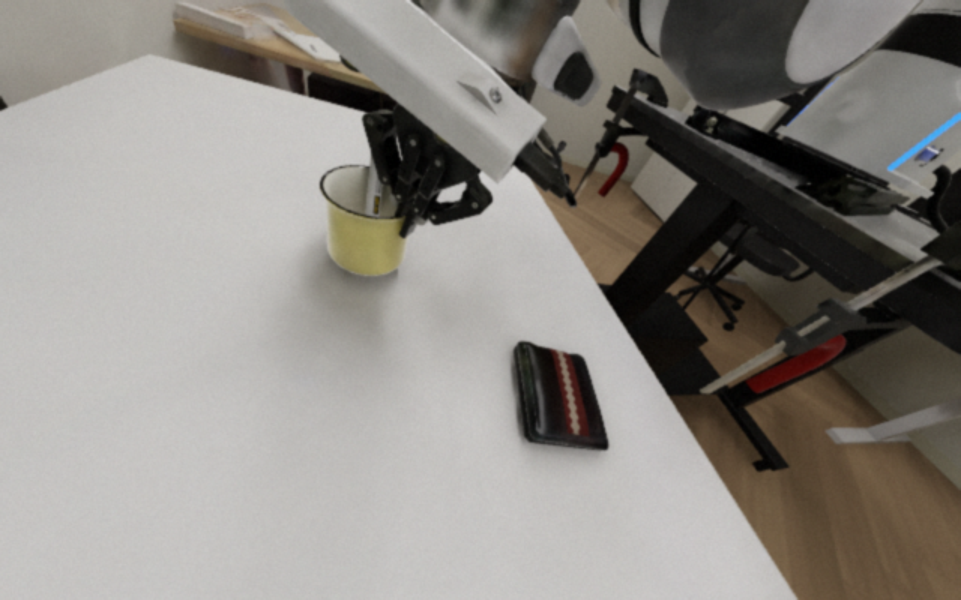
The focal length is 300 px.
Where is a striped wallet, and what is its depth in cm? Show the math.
Position in the image: (562, 407)
Edges: (554, 349), (567, 446)
Span in pixels = sqrt((567 - 554)**2 + (446 - 349)**2) = 98 px
True span ~ 9.7 cm
Depth = focal length * true span / span in pixels = 300 * 9.7 / 98 = 29.7 cm
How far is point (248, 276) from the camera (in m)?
0.311
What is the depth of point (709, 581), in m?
0.247
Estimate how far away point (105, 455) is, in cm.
19.0
